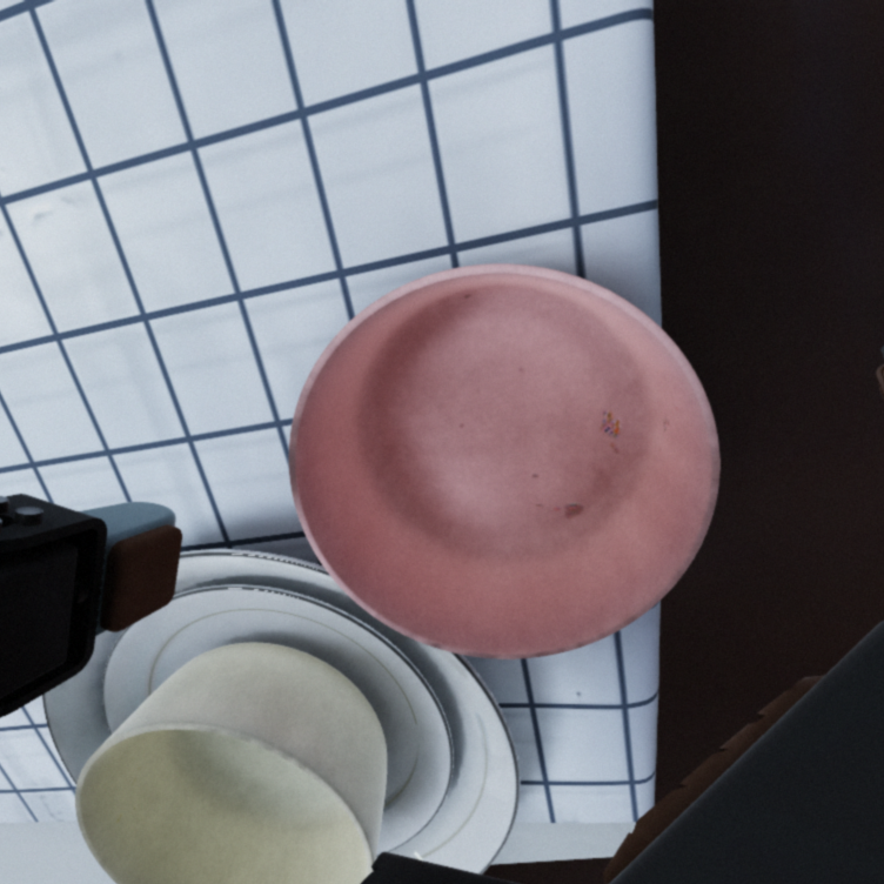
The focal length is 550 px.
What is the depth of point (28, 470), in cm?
23.1
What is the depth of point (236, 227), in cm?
18.1
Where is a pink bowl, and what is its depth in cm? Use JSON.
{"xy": [490, 470], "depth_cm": 19.6}
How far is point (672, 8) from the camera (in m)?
0.698
